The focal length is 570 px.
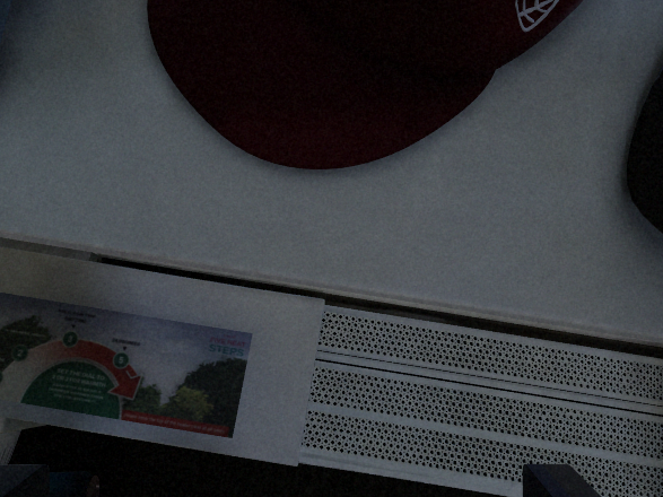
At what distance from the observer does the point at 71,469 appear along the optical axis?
100.2cm

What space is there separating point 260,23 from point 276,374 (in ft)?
0.85

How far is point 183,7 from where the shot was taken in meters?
0.30

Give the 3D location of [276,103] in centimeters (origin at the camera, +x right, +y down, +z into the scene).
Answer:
(-2.8, -7.3, 28.5)

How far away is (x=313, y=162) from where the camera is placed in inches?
11.25

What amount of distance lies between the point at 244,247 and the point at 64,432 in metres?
0.90

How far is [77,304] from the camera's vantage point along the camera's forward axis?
44.7 cm

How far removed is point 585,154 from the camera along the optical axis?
293 millimetres

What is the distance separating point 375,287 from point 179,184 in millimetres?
111

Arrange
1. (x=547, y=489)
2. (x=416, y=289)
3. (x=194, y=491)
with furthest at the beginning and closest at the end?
(x=194, y=491), (x=416, y=289), (x=547, y=489)

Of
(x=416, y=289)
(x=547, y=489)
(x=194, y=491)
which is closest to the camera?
(x=547, y=489)

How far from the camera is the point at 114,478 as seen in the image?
39.34 inches

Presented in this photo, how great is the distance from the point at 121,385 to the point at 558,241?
12.85 inches

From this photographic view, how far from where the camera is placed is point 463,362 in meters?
0.44

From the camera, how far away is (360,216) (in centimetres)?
28.6

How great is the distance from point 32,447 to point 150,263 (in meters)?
0.73

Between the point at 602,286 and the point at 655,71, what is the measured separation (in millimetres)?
124

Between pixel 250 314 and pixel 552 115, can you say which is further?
pixel 250 314

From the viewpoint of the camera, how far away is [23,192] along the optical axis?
28.7 cm

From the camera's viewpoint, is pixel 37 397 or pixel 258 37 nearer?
pixel 258 37

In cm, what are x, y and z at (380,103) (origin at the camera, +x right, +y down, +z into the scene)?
(2.5, -7.4, 28.6)

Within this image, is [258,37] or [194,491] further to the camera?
[194,491]

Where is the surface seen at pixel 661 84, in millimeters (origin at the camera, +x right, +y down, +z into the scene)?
(171, -85, 290)
